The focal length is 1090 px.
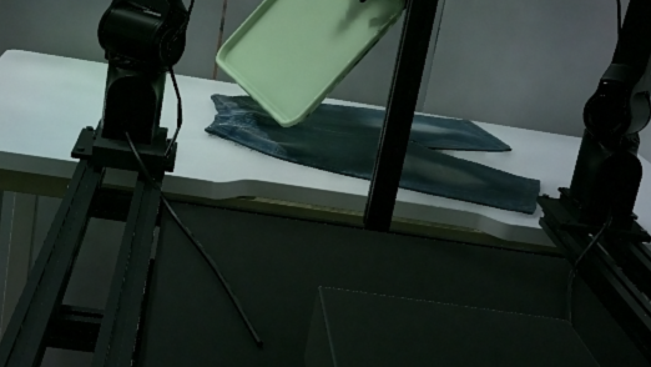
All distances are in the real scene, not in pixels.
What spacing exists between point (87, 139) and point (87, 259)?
2.689 feet

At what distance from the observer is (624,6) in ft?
6.73

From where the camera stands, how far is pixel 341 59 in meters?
1.62

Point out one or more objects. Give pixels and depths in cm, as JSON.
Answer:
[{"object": "thin black cable", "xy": [569, 285], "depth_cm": 125.0}]

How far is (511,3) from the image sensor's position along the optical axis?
6.688 feet

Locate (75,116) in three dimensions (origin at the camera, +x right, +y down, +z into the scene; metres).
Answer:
(-0.374, -0.100, 1.619)

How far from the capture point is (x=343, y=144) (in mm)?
1724

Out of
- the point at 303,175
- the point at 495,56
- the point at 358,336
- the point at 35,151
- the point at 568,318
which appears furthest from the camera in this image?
the point at 495,56

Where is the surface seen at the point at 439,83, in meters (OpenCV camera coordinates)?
(0.218, -0.192, 2.080)

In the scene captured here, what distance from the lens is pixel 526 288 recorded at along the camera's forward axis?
1.23 m

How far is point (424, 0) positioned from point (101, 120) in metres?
0.42

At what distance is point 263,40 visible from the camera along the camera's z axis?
6.004 ft

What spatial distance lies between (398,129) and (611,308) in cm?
32.3

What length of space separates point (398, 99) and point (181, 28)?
272 millimetres

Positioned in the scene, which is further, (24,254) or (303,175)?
(24,254)

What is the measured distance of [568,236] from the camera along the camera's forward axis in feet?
4.53

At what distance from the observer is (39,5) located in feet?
6.48

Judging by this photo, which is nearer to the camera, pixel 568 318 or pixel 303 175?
pixel 568 318
